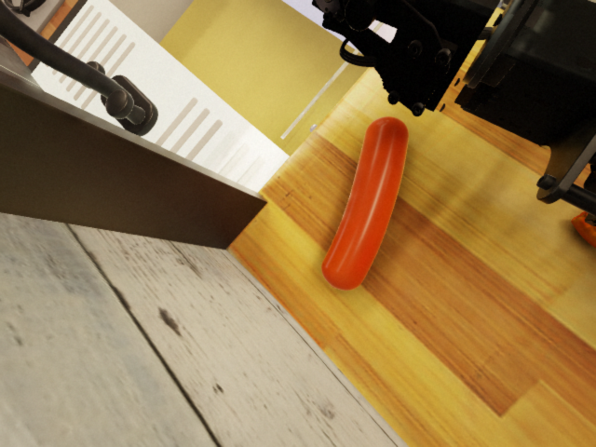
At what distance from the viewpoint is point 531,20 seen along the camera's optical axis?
105 mm

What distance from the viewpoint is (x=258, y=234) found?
0.22 meters

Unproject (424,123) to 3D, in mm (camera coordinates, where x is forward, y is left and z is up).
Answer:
(198, -84, 66)

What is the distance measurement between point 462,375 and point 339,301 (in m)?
0.08

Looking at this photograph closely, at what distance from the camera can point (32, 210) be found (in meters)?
0.10

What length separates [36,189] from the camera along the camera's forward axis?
10.1 centimetres

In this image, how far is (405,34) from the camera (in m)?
0.12

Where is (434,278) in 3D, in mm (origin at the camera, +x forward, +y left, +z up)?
(181, -83, -34)

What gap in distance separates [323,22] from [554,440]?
0.763ft

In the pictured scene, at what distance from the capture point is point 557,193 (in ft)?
0.34

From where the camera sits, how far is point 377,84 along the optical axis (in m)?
0.21

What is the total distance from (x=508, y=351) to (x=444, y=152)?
12.1cm

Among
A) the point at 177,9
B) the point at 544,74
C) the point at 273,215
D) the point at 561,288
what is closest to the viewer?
the point at 544,74

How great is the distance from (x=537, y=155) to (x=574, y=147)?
8.0cm

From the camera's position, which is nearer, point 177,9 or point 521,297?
point 521,297

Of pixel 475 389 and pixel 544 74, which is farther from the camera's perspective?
pixel 475 389

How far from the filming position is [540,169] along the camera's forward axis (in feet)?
0.57
